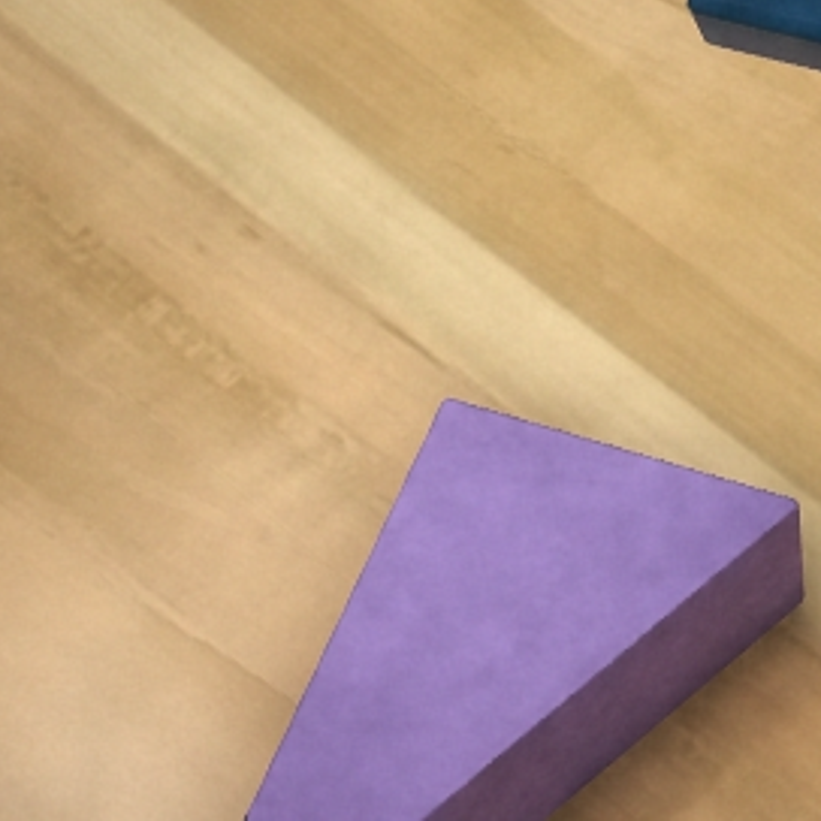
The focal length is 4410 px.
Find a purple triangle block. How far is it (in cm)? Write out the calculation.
Location: (575, 578)
Edges: (356, 582), (655, 724)
Size in pixels = √((655 - 356)² + (724 - 582)²) = 331 px
Physical size ≈ 6.7 cm
Distance from the camera = focal length × physical size / size in pixels = 4410 × 6.7 / 331 = 89.3 cm
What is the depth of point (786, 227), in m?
0.939
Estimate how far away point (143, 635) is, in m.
0.888
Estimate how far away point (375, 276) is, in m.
0.935
